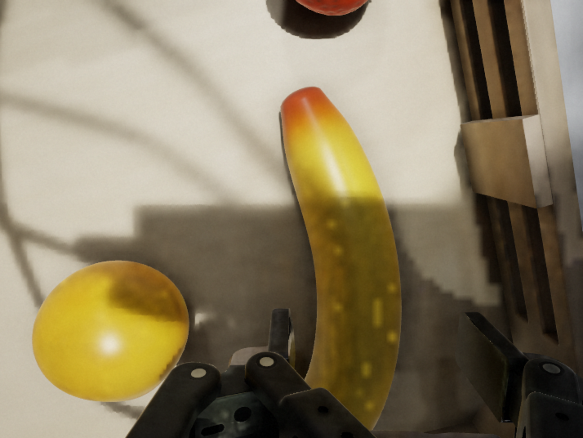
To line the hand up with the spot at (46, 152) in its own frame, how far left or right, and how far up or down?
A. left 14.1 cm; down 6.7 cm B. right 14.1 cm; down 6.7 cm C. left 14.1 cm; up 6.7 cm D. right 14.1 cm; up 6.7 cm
C
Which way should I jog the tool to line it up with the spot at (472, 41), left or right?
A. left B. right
B
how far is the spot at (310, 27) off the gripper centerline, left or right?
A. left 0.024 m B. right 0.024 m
A
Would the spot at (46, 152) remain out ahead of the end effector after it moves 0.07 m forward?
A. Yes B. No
B
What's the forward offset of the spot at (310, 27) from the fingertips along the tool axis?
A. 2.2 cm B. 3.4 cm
B
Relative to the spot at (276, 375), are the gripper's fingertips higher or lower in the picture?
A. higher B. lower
A
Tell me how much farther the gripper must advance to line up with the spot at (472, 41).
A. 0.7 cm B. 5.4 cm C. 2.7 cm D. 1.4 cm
C
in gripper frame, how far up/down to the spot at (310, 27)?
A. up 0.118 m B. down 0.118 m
A
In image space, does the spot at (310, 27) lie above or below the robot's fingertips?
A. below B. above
B
